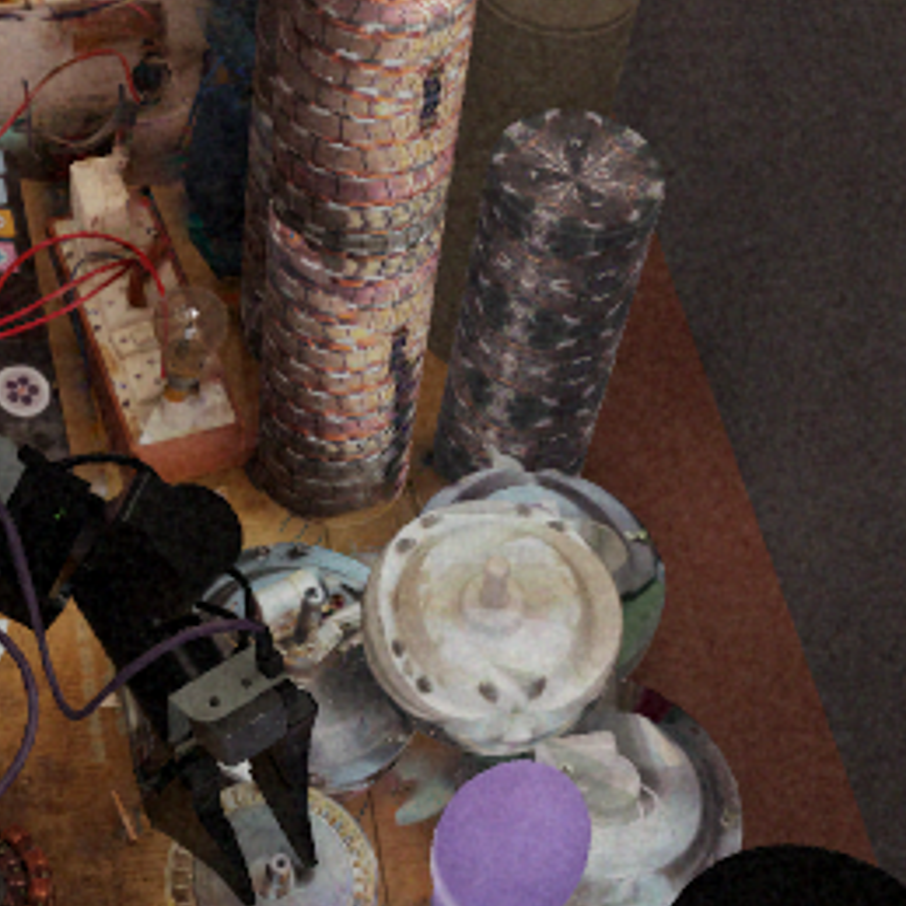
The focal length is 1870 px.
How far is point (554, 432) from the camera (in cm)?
133.9
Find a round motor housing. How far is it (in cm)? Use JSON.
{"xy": [439, 610], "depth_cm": 120.0}
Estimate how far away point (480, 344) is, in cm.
130.1
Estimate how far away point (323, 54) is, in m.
1.072
